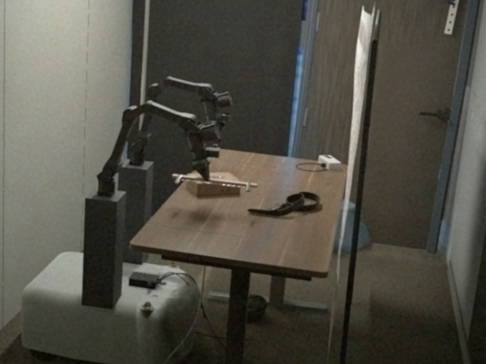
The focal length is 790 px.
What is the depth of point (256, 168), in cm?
397.8
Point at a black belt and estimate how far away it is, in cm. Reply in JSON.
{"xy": [282, 212], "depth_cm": 328.9}
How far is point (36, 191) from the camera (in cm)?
415.1
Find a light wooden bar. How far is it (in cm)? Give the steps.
Location: (248, 187)
Endpoints: (172, 177), (257, 187)
Apparent size = sqrt((257 - 172)^2 + (187 - 177)^2) = 86 px
Real size ≈ 35.6 cm
Depth = focal length * real size / apparent size = 790 * 35.6 / 86 = 327.0 cm
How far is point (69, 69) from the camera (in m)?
4.405
